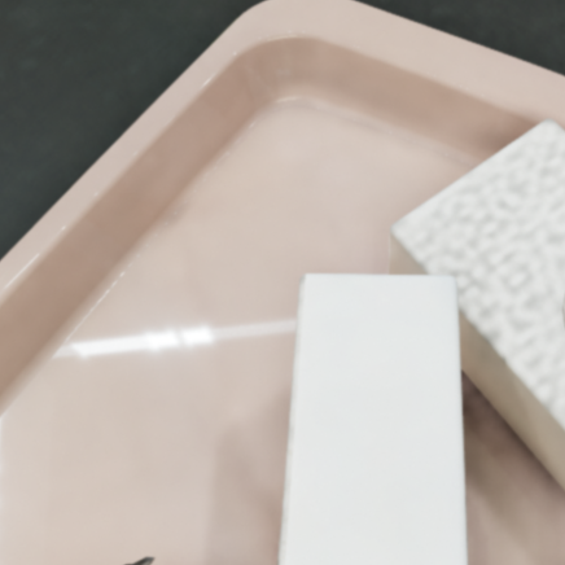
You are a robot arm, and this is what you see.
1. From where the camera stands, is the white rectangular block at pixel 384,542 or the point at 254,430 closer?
The white rectangular block at pixel 384,542, it seems.
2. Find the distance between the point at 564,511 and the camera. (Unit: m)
Looks like 0.130 metres.
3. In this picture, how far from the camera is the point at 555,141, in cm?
Maybe 13.3 centimetres.
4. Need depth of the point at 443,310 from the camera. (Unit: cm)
Somewhere near 10.6 centimetres.
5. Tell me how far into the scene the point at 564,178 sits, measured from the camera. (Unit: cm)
Roughly 13.0 centimetres.
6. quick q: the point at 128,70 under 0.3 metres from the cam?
yes
